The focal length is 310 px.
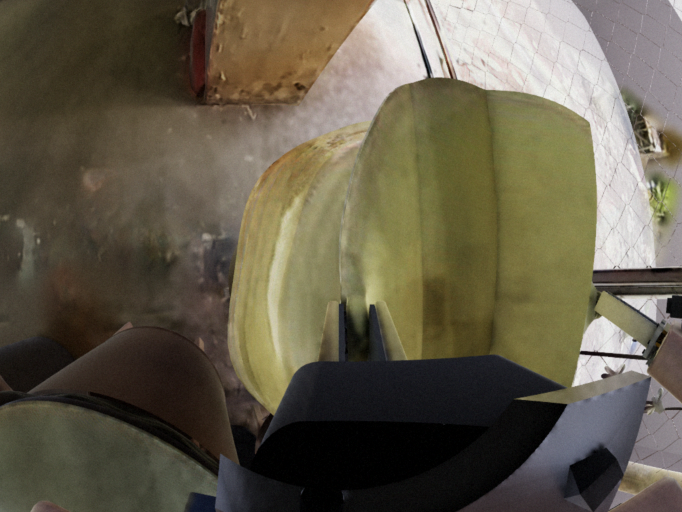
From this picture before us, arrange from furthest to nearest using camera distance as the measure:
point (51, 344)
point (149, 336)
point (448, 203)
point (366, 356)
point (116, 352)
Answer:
point (51, 344), point (149, 336), point (116, 352), point (448, 203), point (366, 356)

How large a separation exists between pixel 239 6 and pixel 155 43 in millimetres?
658

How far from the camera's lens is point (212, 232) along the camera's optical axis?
972 mm

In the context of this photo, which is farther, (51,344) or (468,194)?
(51,344)

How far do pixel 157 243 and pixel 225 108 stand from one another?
55.8 cm

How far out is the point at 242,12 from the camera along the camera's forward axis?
581 millimetres

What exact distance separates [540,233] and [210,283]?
0.954m

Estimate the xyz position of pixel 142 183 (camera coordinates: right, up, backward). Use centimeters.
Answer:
(-67.0, 25.7, -87.1)

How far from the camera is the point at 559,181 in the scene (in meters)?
0.221

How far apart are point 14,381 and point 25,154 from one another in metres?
0.838

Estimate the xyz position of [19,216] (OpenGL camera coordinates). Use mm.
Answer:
(-1123, 166, -641)

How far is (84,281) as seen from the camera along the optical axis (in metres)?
0.758

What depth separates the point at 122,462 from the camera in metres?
0.183

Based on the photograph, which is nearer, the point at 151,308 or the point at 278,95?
the point at 151,308

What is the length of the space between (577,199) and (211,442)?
1.544 feet

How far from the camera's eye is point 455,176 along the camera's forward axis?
0.222m

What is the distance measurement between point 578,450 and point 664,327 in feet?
1.220

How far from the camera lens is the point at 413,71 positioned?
1.447 meters

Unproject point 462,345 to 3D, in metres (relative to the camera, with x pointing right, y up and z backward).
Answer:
(0.106, -0.076, -0.243)

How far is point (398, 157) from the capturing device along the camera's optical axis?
180 millimetres

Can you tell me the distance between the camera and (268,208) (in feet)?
0.787

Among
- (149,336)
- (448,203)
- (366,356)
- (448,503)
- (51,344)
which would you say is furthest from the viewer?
(51,344)

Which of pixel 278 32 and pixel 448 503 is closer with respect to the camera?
pixel 448 503
